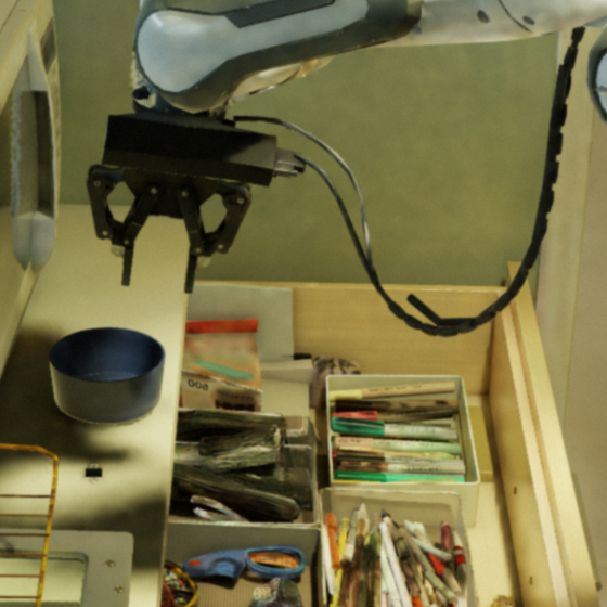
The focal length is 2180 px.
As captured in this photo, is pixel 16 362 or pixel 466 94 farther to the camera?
pixel 466 94

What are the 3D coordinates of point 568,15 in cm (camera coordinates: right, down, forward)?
(18.0, -19.6, 148.0)

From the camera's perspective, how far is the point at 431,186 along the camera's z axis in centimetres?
243.0

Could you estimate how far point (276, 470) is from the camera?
7.466 feet

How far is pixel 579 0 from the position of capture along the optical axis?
1.463m

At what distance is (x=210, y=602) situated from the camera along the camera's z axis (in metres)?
2.101

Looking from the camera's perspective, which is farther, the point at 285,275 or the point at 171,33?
the point at 285,275

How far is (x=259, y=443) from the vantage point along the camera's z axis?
223.8 cm

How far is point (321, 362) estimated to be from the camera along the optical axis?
7.968 feet

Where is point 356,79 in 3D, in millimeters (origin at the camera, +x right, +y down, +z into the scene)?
(57, -244, 2372)

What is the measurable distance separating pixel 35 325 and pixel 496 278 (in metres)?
0.579

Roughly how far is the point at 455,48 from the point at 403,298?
28.6 cm

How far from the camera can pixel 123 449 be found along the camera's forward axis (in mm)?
1966

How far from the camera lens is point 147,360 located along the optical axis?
6.762 feet

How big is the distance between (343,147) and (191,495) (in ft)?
1.416

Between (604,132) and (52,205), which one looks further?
(604,132)

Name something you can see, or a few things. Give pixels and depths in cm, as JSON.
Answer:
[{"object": "blue scissors", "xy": [229, 566], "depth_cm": 211.3}, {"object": "white pen", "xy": [399, 577], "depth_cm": 209.0}, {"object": "dark blue bowl", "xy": [131, 367], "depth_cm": 207.6}]

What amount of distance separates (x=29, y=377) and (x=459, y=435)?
0.539m
